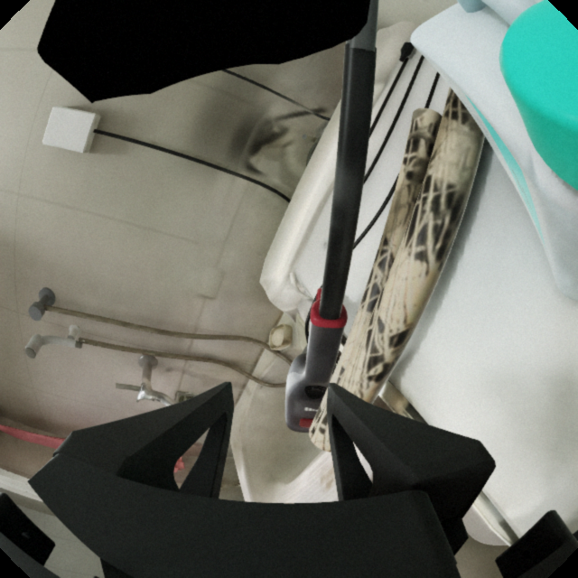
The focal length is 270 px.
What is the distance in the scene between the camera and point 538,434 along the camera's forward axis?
12.2cm

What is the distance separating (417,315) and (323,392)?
211 millimetres

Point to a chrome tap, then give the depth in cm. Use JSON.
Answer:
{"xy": [143, 362], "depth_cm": 64.3}

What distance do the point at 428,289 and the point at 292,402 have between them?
28.6cm

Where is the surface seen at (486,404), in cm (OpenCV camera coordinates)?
(16.8, 9.8, 16.9)

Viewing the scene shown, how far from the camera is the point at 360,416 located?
0.063m

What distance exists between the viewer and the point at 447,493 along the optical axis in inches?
1.31

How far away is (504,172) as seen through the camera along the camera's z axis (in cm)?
17.8

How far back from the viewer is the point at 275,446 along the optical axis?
0.819 metres

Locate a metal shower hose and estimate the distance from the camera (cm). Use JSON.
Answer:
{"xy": [263, 345], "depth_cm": 69.1}

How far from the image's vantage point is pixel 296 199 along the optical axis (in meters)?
0.457

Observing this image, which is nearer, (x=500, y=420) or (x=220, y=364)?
(x=500, y=420)

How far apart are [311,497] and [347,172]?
0.648 metres

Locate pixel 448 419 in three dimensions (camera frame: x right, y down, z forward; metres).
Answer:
(0.145, 0.119, 0.194)

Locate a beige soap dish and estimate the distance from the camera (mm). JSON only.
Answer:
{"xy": [288, 341], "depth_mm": 650}

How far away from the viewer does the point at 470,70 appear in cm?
7.1

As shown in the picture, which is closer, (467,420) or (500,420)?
(500,420)

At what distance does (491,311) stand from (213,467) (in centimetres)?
23.1

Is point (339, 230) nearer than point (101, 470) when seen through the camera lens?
No

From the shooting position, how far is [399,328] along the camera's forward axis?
0.717 feet
